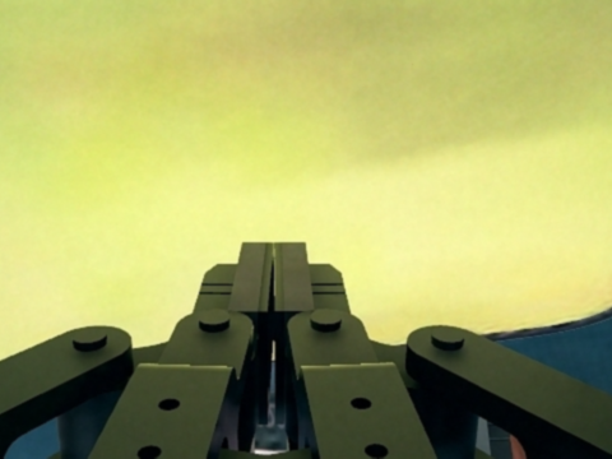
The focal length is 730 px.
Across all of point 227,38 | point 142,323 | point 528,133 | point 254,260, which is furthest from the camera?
point 142,323

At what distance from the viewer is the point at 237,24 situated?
0.554 ft

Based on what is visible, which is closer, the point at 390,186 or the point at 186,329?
the point at 186,329

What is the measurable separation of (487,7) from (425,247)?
92 mm

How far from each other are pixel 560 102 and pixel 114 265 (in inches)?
5.79

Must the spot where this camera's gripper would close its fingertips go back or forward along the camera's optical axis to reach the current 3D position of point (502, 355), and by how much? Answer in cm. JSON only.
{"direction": "back", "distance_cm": 4.7}

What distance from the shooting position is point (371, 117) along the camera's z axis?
193 mm

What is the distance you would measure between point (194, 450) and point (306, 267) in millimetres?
67

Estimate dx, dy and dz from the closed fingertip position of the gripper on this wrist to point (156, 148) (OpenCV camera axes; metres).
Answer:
(-0.034, -0.036, 0.046)

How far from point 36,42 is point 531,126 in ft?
0.422

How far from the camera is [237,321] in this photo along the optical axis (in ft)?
0.377

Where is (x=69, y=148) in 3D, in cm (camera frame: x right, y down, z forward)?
(-6.4, -2.2, 19.8)

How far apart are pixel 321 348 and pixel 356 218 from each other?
122mm

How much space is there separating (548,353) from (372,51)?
0.184 metres

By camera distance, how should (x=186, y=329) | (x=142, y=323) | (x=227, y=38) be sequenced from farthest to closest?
(x=142, y=323)
(x=227, y=38)
(x=186, y=329)

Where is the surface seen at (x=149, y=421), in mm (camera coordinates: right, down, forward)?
(-17, 21, 80)

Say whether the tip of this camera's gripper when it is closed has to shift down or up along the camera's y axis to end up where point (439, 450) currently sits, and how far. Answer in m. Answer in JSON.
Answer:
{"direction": "down", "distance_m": 0.019}

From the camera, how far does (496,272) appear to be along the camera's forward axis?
0.829 ft

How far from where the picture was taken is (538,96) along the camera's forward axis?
0.190m

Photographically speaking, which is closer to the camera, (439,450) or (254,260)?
(439,450)

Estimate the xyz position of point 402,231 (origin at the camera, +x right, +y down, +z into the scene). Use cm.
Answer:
(3.1, 0.1, 23.2)

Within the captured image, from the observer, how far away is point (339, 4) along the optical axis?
16.5cm

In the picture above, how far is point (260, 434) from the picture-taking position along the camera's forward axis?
1.019 feet

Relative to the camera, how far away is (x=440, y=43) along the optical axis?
0.575 feet

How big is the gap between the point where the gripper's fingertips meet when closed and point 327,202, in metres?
0.072

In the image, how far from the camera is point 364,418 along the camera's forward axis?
0.081 m

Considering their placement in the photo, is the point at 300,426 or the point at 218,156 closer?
the point at 300,426
